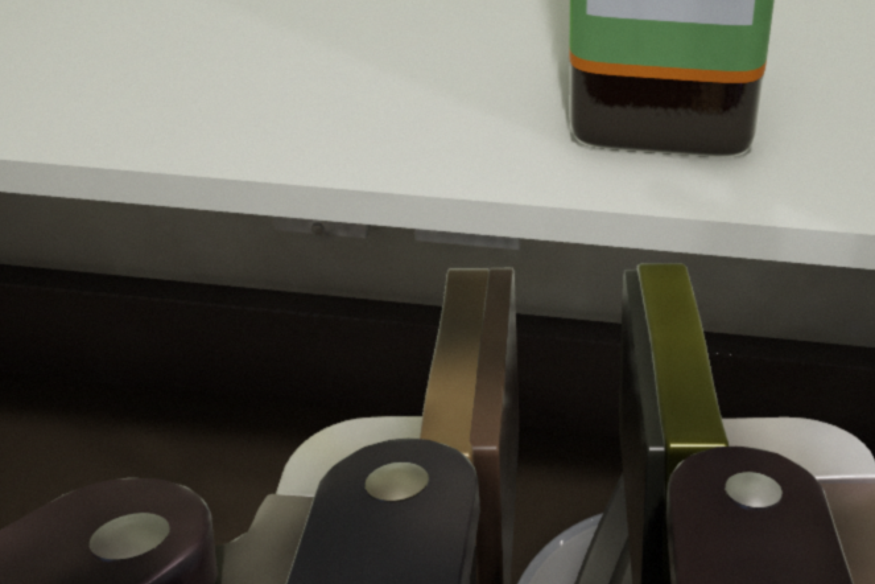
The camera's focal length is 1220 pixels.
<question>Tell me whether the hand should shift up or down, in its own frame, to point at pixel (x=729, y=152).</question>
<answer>For pointing at pixel (x=729, y=152), the required vertical shift in the gripper frame is down.</answer>
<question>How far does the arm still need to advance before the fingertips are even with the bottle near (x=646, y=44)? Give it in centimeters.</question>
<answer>Along the tool axis, the bottle near (x=646, y=44) sits beyond the tool tip by 29.9 centimetres.</answer>
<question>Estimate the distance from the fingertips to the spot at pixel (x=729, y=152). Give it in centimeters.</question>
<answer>Measured from the fingertips, the spot at pixel (x=729, y=152) is 32.8 centimetres away.</answer>
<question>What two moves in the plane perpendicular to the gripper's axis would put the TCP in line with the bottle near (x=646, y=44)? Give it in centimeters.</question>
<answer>In the tool frame, pointing the fingers straight at the bottle near (x=646, y=44) calls for a shift of 2.8 centimetres right and 4.7 centimetres down.</answer>
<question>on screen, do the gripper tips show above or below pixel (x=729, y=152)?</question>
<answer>The gripper tips appear below pixel (x=729, y=152) in the 2D image.</answer>
